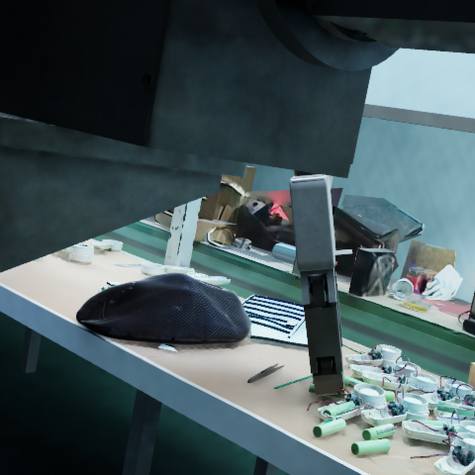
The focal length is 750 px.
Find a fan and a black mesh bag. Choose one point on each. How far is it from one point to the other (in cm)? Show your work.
Fan: at (414, 411), depth ≈ 96.2 cm
Black mesh bag: at (158, 309), depth ≈ 110.5 cm
Gap across the image ≈ 37.1 cm
Depth gap = 110.5 - 96.2 = 14.3 cm
Straight-line distance = √(gap across the image² + depth gap²) = √(37.1² + 14.3²) = 39.8 cm
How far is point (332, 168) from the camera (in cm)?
50.7
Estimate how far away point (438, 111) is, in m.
1.71
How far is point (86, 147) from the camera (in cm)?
45.4
